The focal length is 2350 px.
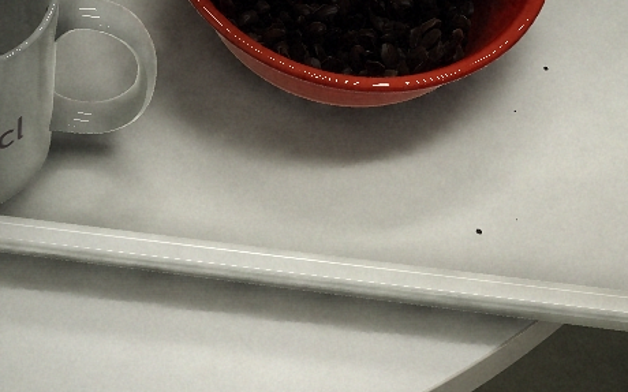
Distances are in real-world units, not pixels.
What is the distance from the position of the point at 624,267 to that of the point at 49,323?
0.765 ft

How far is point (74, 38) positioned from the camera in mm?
985

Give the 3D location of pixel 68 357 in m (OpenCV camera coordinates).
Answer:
(-0.094, 0.062, 0.907)

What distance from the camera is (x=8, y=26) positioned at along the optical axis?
3.099 ft

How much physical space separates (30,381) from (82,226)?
63 mm

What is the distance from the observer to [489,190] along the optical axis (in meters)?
0.968

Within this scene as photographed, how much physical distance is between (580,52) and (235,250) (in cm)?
20.0

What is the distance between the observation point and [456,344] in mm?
931

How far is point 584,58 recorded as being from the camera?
1013 mm

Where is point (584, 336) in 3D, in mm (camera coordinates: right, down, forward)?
(208, 108, 1802)

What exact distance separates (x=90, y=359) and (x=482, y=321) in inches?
6.18

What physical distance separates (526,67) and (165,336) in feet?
0.673

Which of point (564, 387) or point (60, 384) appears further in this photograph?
point (564, 387)

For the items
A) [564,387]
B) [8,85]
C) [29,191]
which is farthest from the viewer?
[564,387]

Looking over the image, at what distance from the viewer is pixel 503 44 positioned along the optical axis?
94.2 cm

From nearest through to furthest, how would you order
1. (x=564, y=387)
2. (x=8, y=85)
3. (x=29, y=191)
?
1. (x=8, y=85)
2. (x=29, y=191)
3. (x=564, y=387)

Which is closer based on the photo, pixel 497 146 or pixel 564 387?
pixel 497 146

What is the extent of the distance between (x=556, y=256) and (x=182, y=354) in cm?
15.9

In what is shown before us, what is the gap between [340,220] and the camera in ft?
3.120

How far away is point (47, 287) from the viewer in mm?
923

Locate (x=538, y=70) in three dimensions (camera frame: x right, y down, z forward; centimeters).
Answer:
(9.6, -5.4, 100.7)

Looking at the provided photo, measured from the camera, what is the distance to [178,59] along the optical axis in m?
0.986
